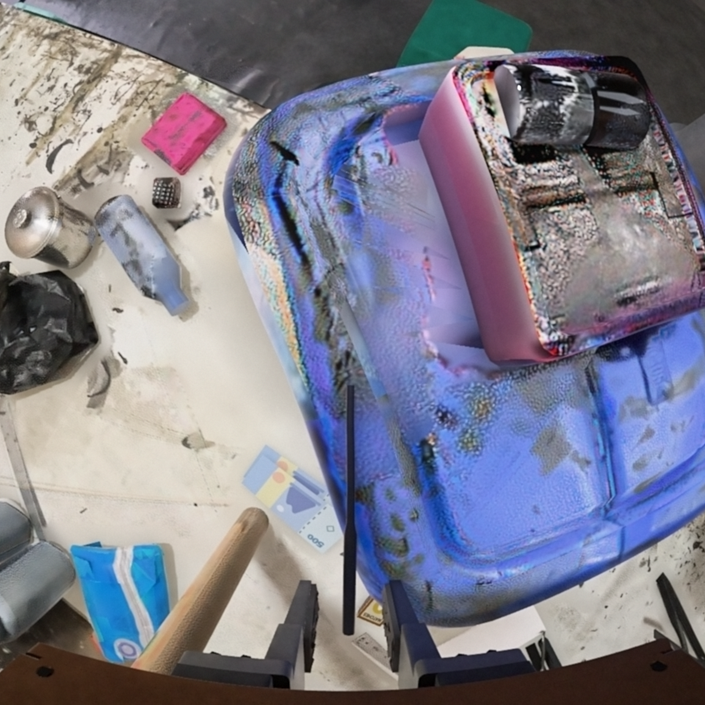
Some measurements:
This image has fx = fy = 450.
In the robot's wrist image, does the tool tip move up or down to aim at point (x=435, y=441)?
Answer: Up, toward point (x=435, y=441).
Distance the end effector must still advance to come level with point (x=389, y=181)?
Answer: 6 millimetres ahead.
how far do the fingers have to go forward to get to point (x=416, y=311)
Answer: 5 millimetres along the approach axis.
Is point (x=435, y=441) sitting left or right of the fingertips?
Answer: Right for point (x=435, y=441).
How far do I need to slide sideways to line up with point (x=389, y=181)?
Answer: 15 millimetres to the right or so.
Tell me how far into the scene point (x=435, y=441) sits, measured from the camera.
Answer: Depth: 162 millimetres.
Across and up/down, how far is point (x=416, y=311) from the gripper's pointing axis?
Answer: Move the gripper 24 millimetres to the right and 110 millimetres up.
